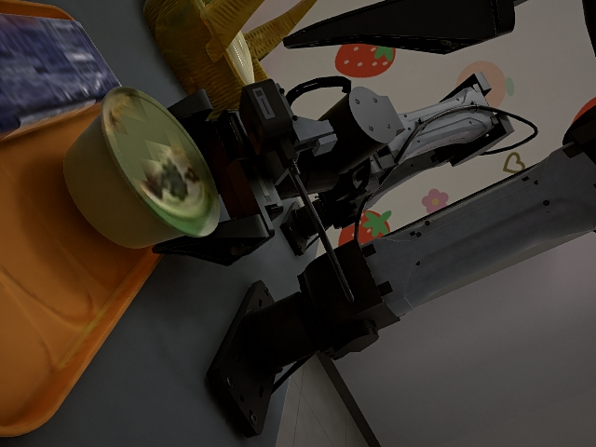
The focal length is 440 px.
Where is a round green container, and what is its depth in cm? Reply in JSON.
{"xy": [148, 201], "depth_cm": 25.7}
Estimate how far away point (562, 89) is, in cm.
100.4
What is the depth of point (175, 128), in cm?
33.8
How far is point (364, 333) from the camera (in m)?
0.374
